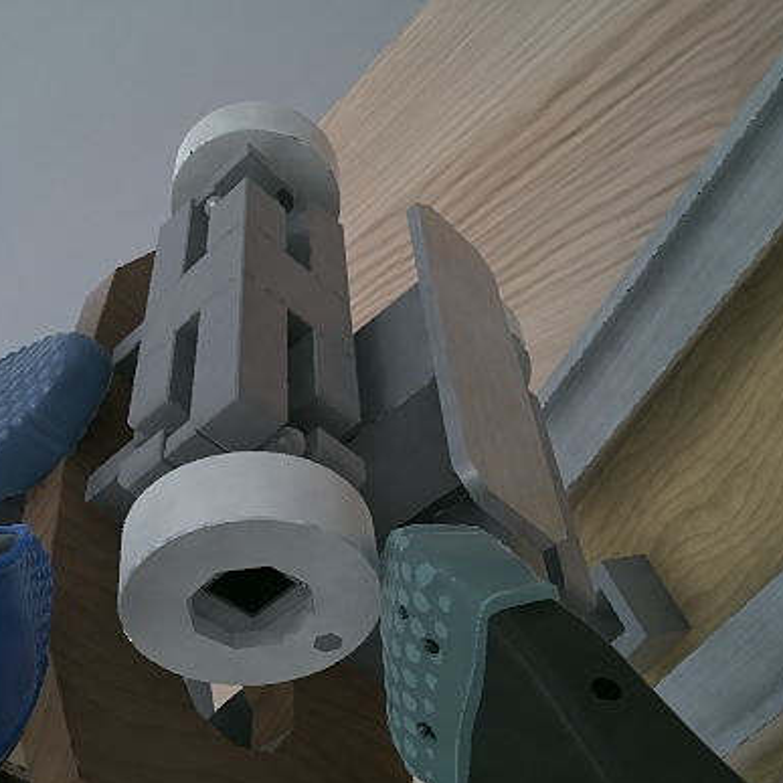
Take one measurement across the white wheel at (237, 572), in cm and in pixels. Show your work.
True size ≈ 3.2 cm
Endpoints: (119, 615), (372, 524)
Size in the image = √((372 - 119)² + (615 - 524)²) = 269 px
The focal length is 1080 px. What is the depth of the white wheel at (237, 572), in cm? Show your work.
Distance from the camera = focal length × true size / size in the image = 1080 × 3.2 / 269 = 12.8 cm
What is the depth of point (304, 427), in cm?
15.5
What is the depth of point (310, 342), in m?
0.161
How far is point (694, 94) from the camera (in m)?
0.328
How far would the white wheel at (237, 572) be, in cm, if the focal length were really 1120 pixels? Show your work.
Distance from the camera = focal length × true size / size in the image = 1120 × 3.2 / 269 = 13.3 cm
